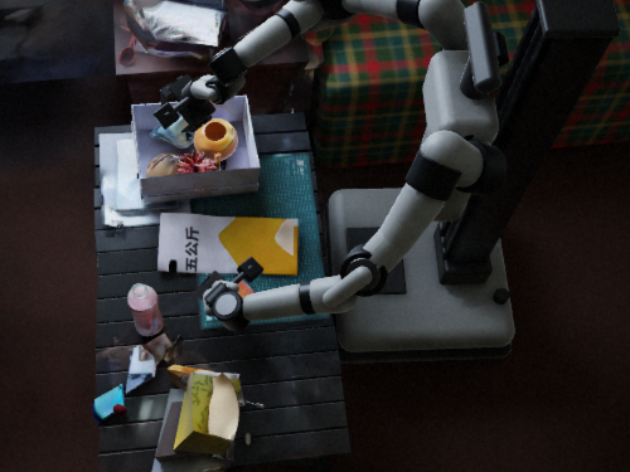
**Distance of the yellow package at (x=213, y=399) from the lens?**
Its depth is about 1.73 m.

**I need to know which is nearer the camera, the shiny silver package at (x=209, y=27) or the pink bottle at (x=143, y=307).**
Going with the pink bottle.

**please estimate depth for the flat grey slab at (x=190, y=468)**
1.81 m from the camera.

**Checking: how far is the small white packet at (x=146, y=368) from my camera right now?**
The depth is 1.91 m.

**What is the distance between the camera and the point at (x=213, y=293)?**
1.76 m or so.

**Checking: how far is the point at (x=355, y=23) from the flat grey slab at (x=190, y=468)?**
Roughly 1.28 m.

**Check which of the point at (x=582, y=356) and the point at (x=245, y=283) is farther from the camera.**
The farther one is the point at (x=582, y=356).

